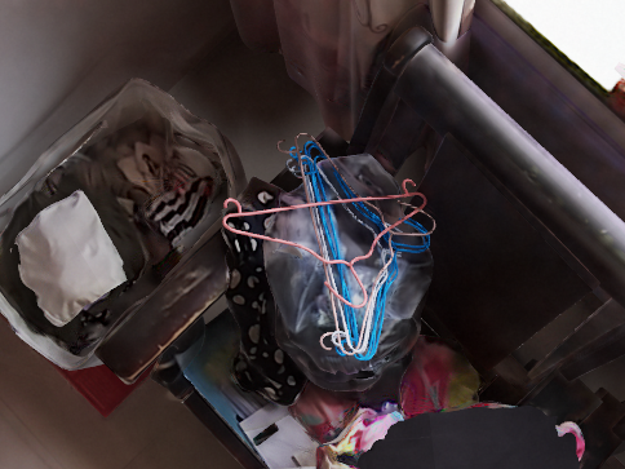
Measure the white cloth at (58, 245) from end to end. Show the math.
Actual size ≈ 21.1 cm
Endpoints: (37, 213), (94, 301)
Size in pixels = √((94 − 37)² + (301 − 213)²) = 105 px
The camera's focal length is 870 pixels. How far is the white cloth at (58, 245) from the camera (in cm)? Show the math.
Distance = focal length × actual size ÷ size in pixels = 870 × 21.1 ÷ 105 = 174.8 cm
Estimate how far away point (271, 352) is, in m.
1.71
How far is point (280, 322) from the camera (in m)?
1.58
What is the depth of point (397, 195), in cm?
157.9
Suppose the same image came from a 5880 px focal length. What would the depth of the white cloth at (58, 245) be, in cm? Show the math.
Distance = focal length × actual size ÷ size in pixels = 5880 × 21.1 ÷ 105 = 1181.6 cm
